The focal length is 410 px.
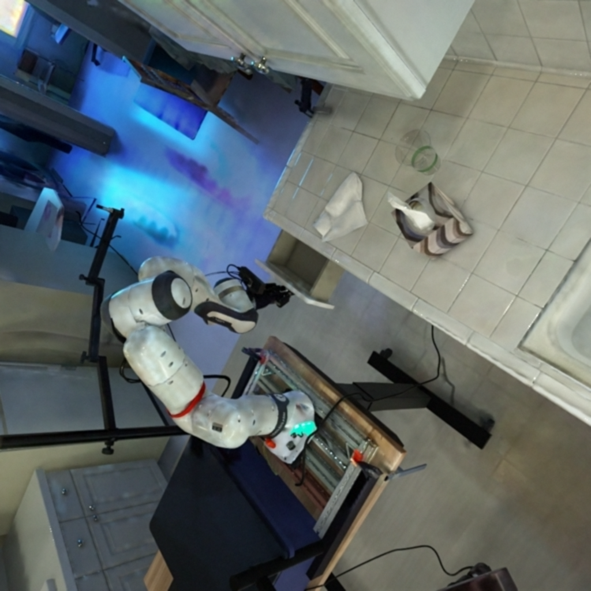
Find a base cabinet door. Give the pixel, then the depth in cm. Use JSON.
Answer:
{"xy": [97, 505], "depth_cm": 247.9}

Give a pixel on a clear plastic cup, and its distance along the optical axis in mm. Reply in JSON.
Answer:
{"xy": [426, 156], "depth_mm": 989}

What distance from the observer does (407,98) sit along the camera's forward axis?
59.0cm

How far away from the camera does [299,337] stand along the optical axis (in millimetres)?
2483

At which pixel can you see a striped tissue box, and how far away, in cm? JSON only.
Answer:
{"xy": [432, 247], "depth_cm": 97.2}

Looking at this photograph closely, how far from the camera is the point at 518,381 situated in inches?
66.08

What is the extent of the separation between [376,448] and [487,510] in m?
0.90

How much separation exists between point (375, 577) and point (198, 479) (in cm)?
119.0

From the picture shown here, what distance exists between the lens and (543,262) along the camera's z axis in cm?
87.3

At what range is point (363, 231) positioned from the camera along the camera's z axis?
3.911ft

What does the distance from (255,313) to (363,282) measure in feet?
3.65

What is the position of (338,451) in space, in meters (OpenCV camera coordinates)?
(0.122, 0.444, 1.175)

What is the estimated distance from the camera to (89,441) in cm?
109.2

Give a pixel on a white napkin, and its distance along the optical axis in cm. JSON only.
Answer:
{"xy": [352, 216], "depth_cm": 122.0}

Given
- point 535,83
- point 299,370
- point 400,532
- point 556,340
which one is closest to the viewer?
point 556,340

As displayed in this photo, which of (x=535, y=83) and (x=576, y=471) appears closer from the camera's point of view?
(x=535, y=83)

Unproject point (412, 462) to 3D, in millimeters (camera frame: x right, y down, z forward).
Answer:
(540, 772, 1907)

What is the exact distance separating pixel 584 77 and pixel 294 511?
1.31 metres

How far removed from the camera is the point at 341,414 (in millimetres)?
1224

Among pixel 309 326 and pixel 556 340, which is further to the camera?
pixel 309 326

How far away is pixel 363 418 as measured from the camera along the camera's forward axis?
46.72 inches
